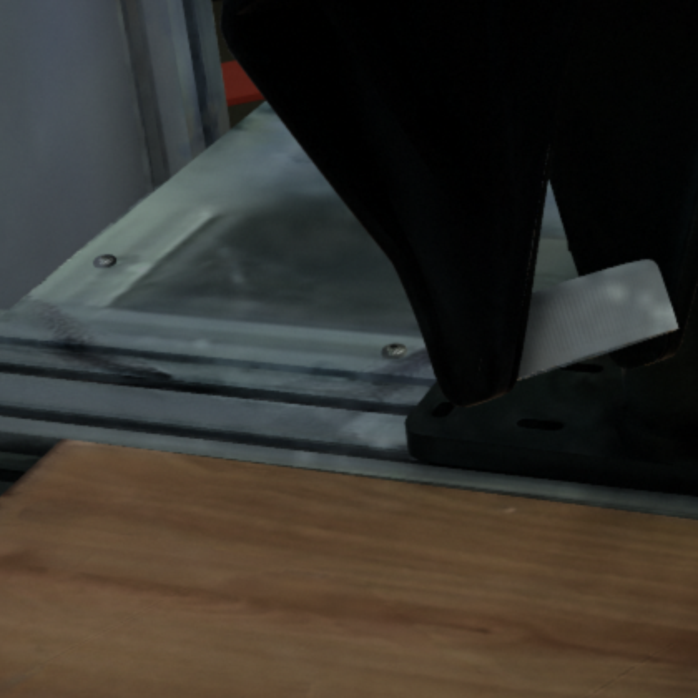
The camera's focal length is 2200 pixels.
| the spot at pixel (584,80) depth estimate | 0.38 metres |
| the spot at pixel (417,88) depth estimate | 0.35 metres |
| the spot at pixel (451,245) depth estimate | 0.36 metres |
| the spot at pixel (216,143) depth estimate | 1.00 metres |
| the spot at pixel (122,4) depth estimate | 1.01 metres |
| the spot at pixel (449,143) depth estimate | 0.35 metres |
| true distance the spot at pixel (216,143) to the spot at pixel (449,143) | 0.65 metres |
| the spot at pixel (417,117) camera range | 0.35 metres |
